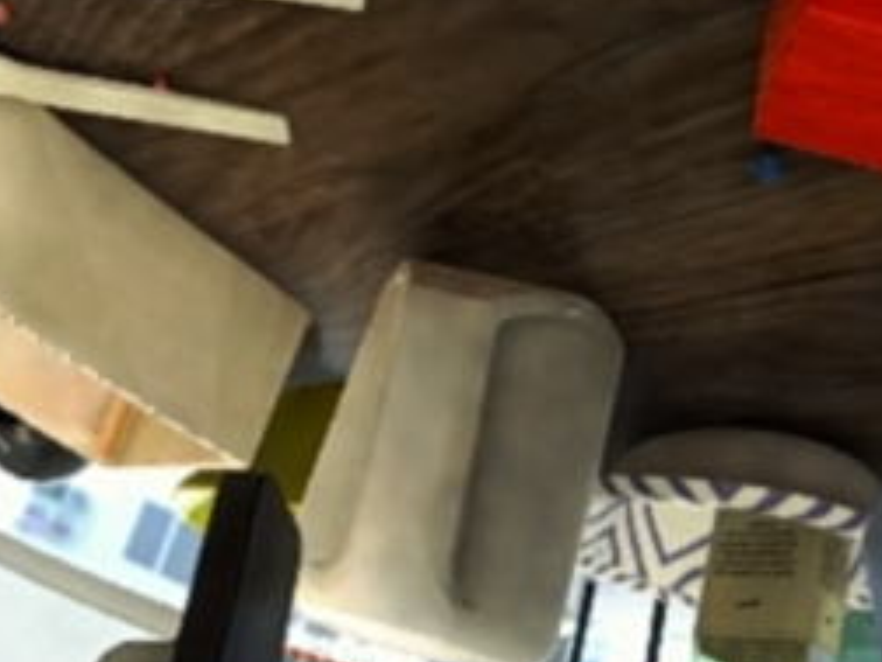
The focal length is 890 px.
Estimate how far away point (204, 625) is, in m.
0.094
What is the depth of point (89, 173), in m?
0.248
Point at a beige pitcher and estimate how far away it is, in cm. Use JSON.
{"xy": [418, 460], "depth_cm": 19.3}
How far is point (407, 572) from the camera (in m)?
0.189
